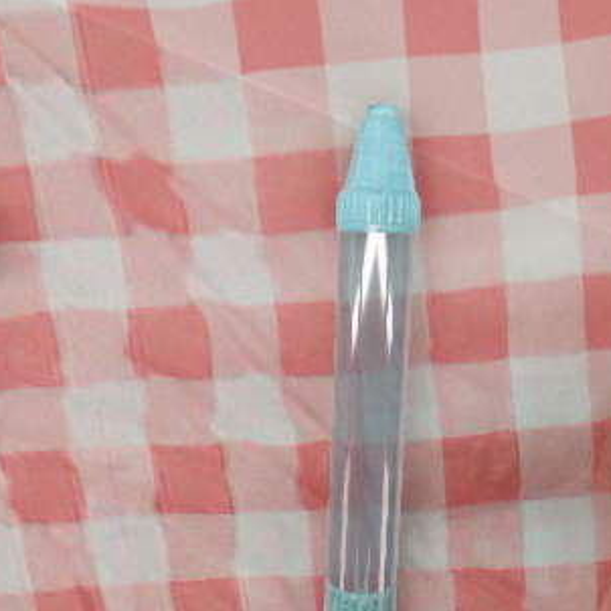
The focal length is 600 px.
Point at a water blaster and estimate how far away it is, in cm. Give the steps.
Location: (365, 344)
Endpoints: (330, 502), (400, 505)
Span in pixels = sqrt((400 - 330)**2 + (505 - 502)**2) = 70 px
Real span ~ 2.7 cm
Depth = focal length * real span / span in pixels = 600 * 2.7 / 70 = 23.1 cm
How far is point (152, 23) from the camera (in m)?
0.228
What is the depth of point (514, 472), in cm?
25.2
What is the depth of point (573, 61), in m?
0.229
